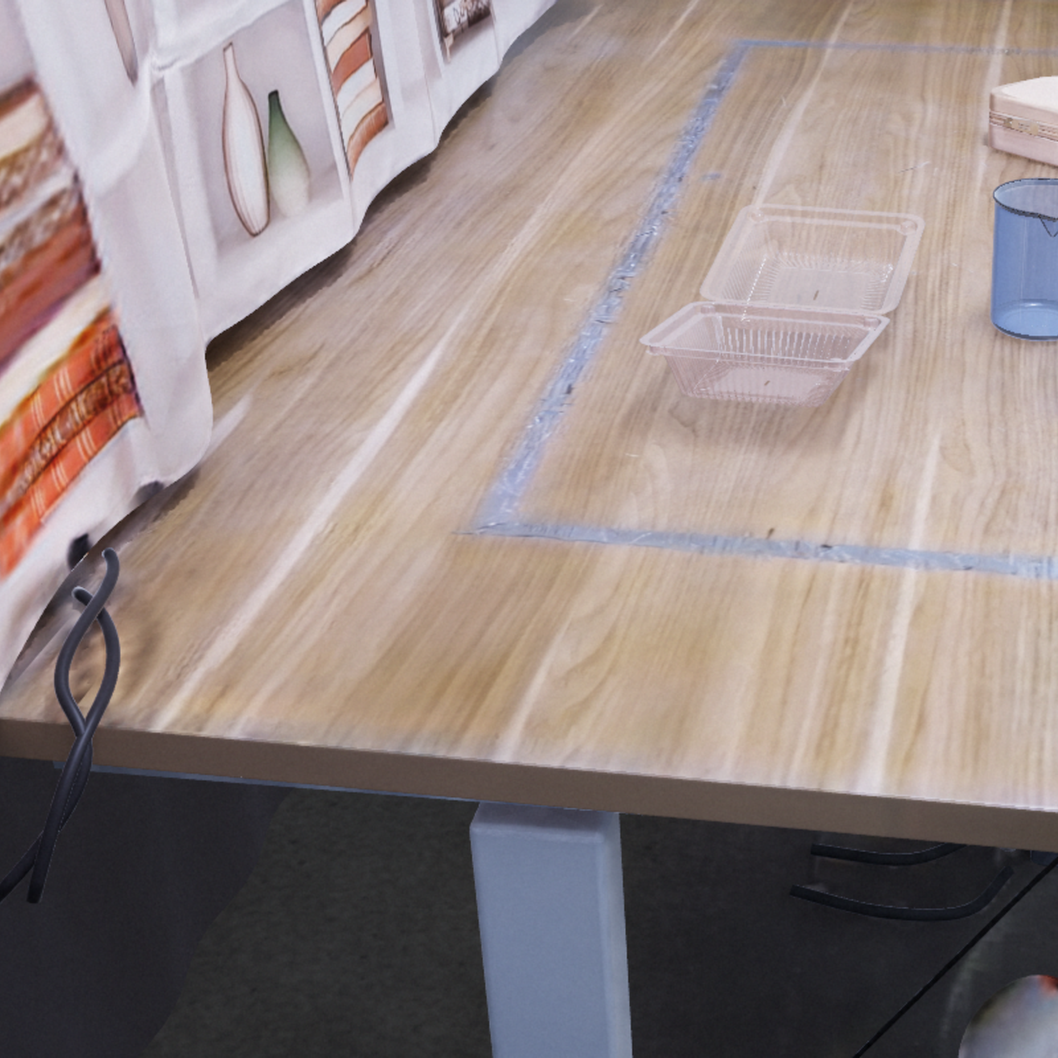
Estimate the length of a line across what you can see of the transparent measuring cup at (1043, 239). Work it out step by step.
True size ≈ 11.6 cm
Edges: (1040, 341), (1045, 177)
Apparent size = sqrt((1045 - 1040)^2 + (341 - 177)^2) = 164 px
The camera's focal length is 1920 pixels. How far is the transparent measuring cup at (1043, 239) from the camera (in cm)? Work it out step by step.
Distance from the camera = focal length * true size / apparent size = 1920 * 11.6 / 164 = 135.8 cm
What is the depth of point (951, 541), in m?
1.08
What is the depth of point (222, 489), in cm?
113.6
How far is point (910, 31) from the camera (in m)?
2.03
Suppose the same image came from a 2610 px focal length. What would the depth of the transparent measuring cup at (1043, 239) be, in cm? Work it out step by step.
Distance from the camera = focal length * true size / apparent size = 2610 * 11.6 / 164 = 184.6 cm
